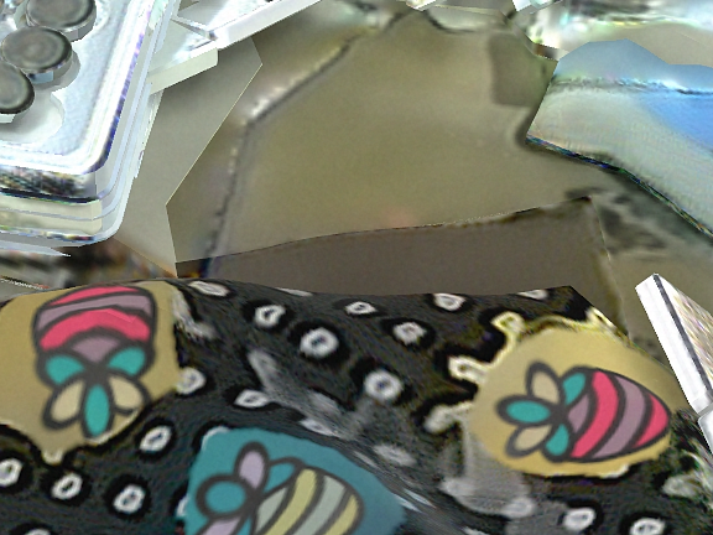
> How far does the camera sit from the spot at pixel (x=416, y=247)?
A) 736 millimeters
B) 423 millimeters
B
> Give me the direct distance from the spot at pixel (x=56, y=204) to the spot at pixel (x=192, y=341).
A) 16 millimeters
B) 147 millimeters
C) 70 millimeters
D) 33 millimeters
D
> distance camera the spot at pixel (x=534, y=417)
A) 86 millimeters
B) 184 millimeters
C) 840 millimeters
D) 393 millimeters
D
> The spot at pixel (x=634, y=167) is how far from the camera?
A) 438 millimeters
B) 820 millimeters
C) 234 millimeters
A
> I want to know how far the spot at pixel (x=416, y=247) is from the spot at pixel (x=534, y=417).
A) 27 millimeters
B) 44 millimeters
B
